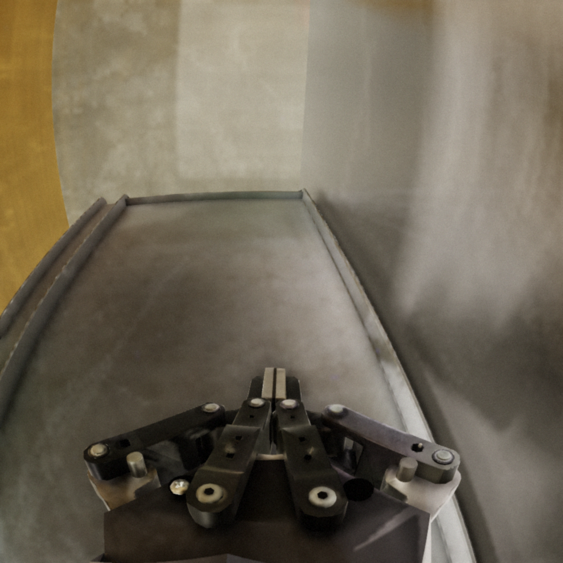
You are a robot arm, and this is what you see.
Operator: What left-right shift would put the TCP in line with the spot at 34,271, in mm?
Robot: left by 242 mm
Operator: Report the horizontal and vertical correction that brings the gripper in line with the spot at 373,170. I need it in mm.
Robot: right by 79 mm / up by 142 mm
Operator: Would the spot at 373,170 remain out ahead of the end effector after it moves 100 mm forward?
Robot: no
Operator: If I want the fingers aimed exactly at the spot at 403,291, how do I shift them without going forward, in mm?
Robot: right by 86 mm / up by 48 mm
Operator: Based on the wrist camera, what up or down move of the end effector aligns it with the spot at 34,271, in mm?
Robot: up by 61 mm
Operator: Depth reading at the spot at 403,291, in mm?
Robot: 179 mm
